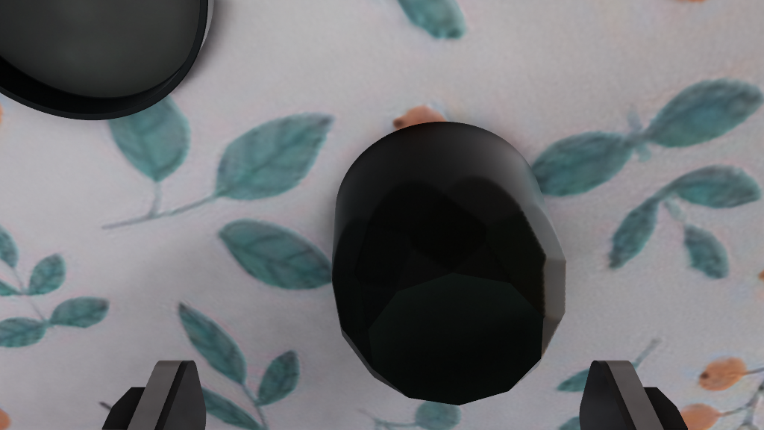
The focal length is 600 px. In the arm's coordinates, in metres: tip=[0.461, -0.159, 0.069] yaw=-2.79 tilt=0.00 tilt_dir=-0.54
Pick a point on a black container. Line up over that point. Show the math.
Black container: pixel (471, 270)
Going straight down, the gripper lands at: (391, 301)
Gap right in the image ~ 0.020 m
Gap up in the image ~ 0.010 m
Image right, in the arm's axes = (cos(yaw), sin(yaw)) = (cos(-2.79), sin(-2.79)) = (-0.939, -0.344)
Image up, in the arm's axes = (-sin(yaw), cos(yaw)) = (0.344, -0.939)
Move = gap right * image right + gap up * image up = 0.020 * (-0.939, -0.344) + 0.010 * (0.344, -0.939) = (-0.015, -0.016) m
Target = tip + move = (0.461, -0.159) + (-0.015, -0.016) = (0.446, -0.175) m
Length of the move = sqrt((-0.015)**2 + (-0.016)**2) = 0.022 m
Already lined up (within 0.02 m)? 0.022 >= 0.02, so no
